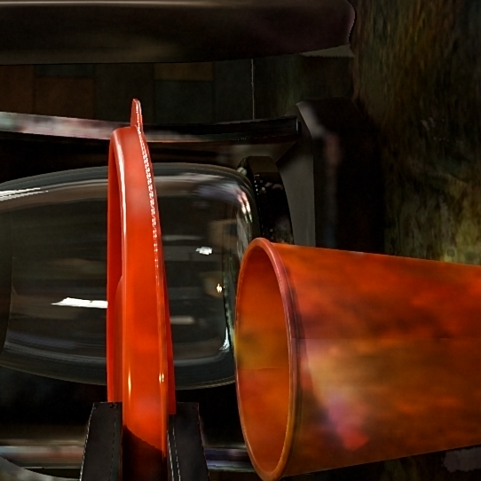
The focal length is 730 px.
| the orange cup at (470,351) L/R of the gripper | Right. |
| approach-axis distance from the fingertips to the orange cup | 54 millimetres. |
